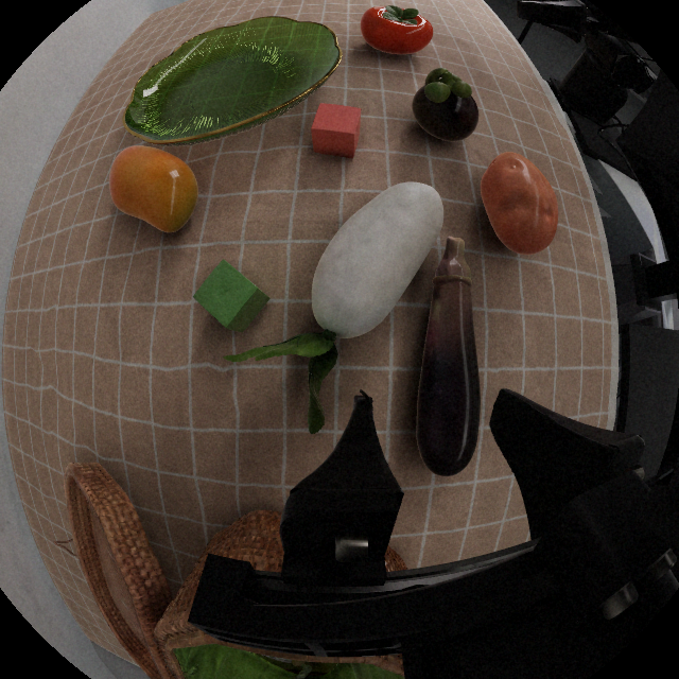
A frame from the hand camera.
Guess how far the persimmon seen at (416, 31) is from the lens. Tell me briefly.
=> About 18.1 centimeters.
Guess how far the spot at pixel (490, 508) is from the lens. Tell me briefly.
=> About 20.1 centimeters.
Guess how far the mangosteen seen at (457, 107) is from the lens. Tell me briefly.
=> About 17.1 centimeters.
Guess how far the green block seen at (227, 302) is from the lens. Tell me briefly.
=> About 17.6 centimeters.
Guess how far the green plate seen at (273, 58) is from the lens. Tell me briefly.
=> About 22.4 centimeters.
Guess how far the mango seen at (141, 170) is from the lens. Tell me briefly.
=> About 16.2 centimeters.
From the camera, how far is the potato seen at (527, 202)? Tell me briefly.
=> Roughly 15.6 centimeters.
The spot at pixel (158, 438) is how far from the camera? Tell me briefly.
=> Approximately 20.4 centimeters.
